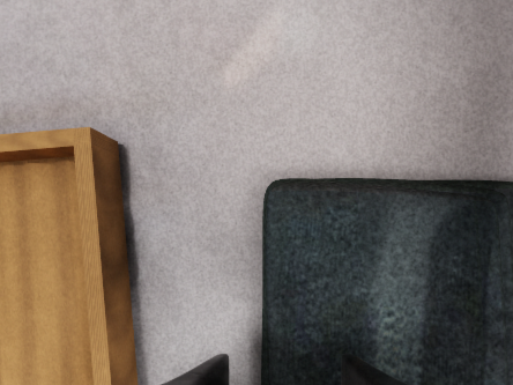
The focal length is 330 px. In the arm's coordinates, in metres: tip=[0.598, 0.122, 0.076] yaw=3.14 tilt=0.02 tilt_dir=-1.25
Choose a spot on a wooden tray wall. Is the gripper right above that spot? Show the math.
Wooden tray wall: at (103, 293)
Where the gripper would land: (282, 350)
Offset right in the image: about -0.081 m
Offset up in the image: about 0.030 m
Image right, in the arm's axes = (cos(yaw), sin(yaw)) = (cos(3.14), sin(3.14)) = (-1.000, 0.002)
Image up, in the arm's axes = (-sin(yaw), cos(yaw)) = (-0.002, -1.000)
Move = offset right * image right + offset up * image up = -0.081 * (-1.000, 0.002) + 0.030 * (-0.002, -1.000) = (0.081, -0.030) m
Goal = tip + move = (0.598, 0.122) + (0.081, -0.030) = (0.679, 0.092) m
Distance to move = sqrt(0.081^2 + (-0.030)^2) = 0.086 m
Lined up (within 0.02 m)? 0.086 >= 0.02, so no
